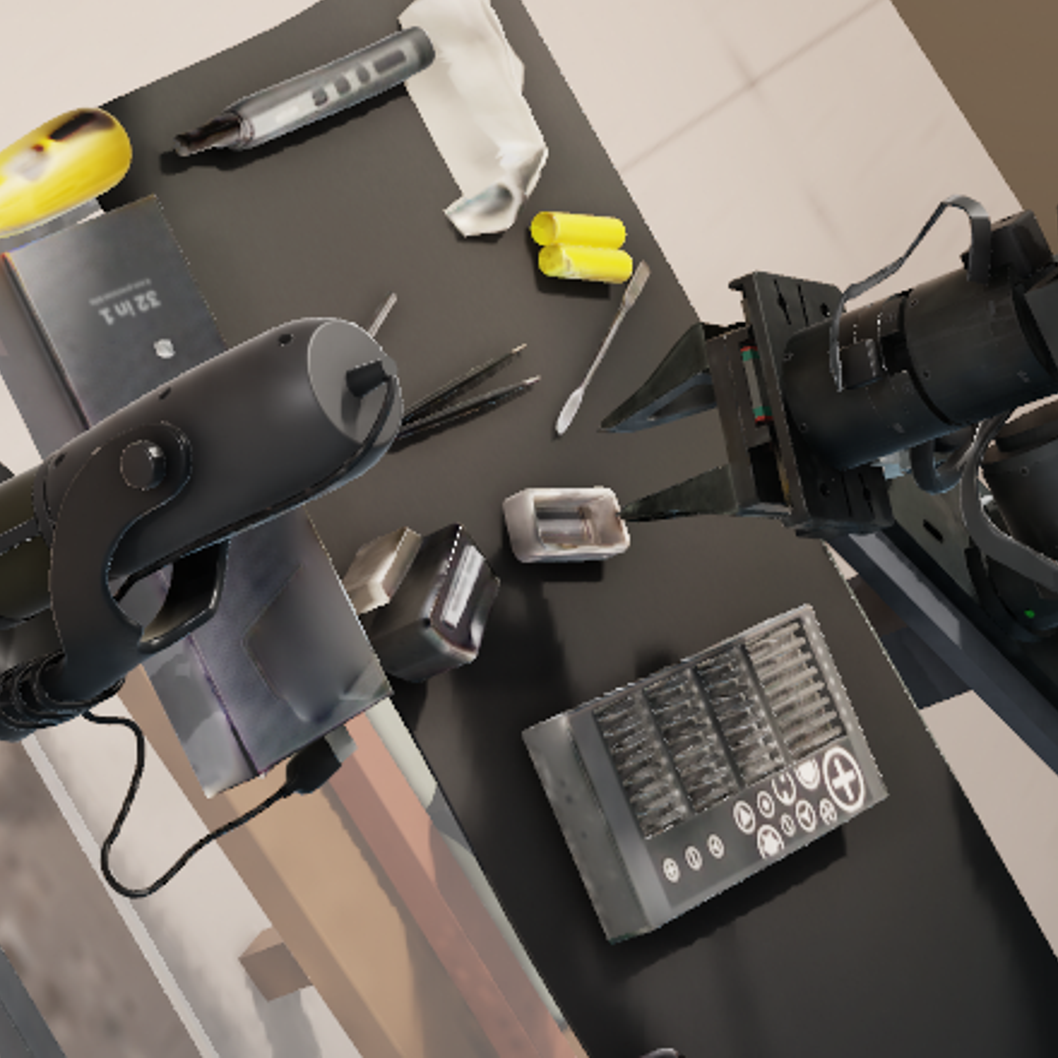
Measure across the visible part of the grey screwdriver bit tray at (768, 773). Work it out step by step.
True size ≈ 9.1 cm
Edges: (661, 668), (754, 872)
Size in the image = √((754 − 661)² + (872 − 668)²) = 224 px
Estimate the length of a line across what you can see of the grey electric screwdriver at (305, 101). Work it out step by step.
True size ≈ 2.0 cm
Edges: (295, 77), (314, 122)
Size in the image = √((314 − 295)² + (122 − 77)²) = 49 px
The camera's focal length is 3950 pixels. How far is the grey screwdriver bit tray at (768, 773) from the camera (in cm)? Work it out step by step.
Distance = focal length × true size ÷ size in the image = 3950 × 9.1 ÷ 224 = 160.5 cm
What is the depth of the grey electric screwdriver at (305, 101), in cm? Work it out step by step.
Distance = focal length × true size ÷ size in the image = 3950 × 2.0 ÷ 49 = 161.2 cm
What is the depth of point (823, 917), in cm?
167.7
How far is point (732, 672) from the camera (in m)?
1.646
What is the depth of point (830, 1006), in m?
1.658
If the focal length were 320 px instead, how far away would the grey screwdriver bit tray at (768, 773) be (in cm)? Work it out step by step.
Distance = focal length × true size ÷ size in the image = 320 × 9.1 ÷ 224 = 13.0 cm
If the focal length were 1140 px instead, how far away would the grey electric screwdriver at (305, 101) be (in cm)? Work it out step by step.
Distance = focal length × true size ÷ size in the image = 1140 × 2.0 ÷ 49 = 46.5 cm
